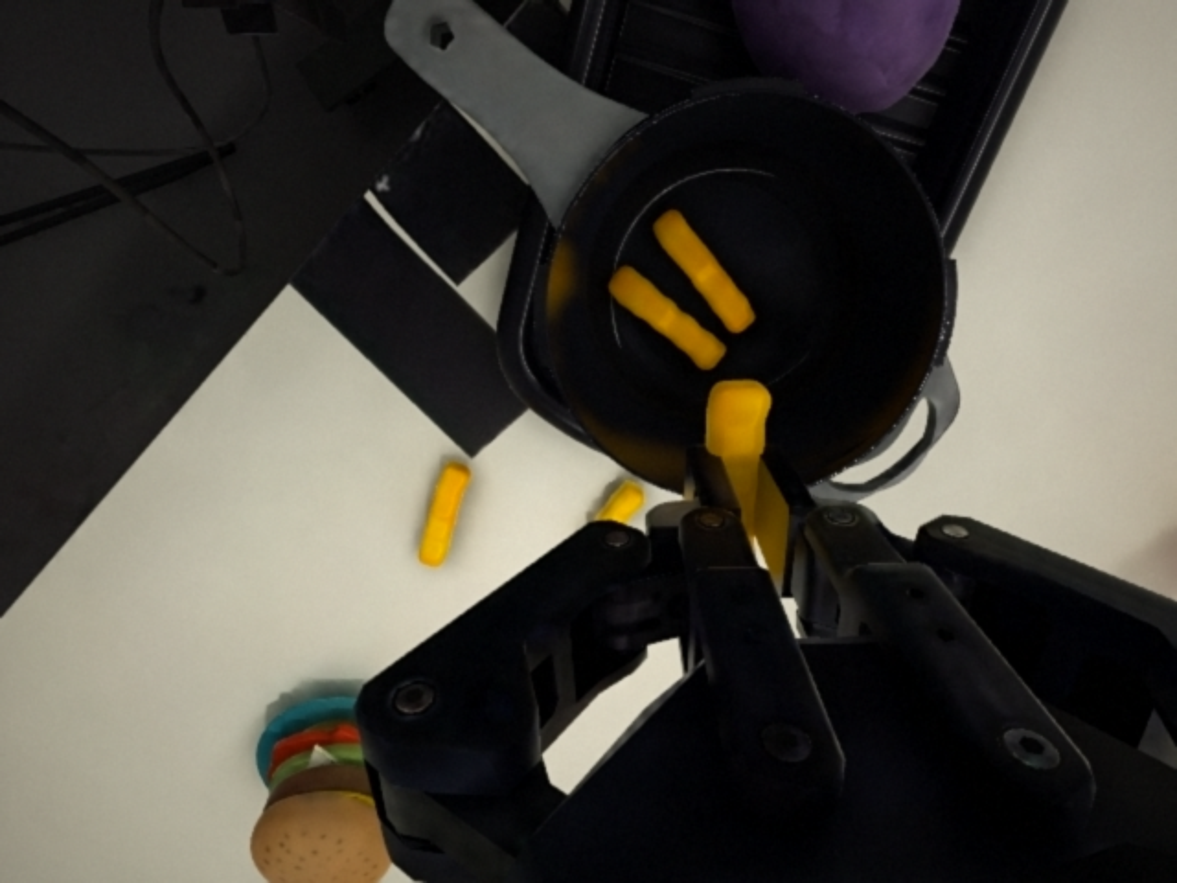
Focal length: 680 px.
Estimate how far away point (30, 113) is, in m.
0.974
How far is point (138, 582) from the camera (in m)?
0.339
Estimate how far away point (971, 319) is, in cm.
28.1
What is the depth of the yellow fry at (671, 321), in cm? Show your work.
Real size ≈ 5.3 cm
Endpoints: (614, 275), (718, 360)
Apparent size = √((718 - 614)² + (360 - 275)²) = 134 px
Distance from the camera = focal length · real size / apparent size = 680 · 5.3 / 134 = 26.9 cm
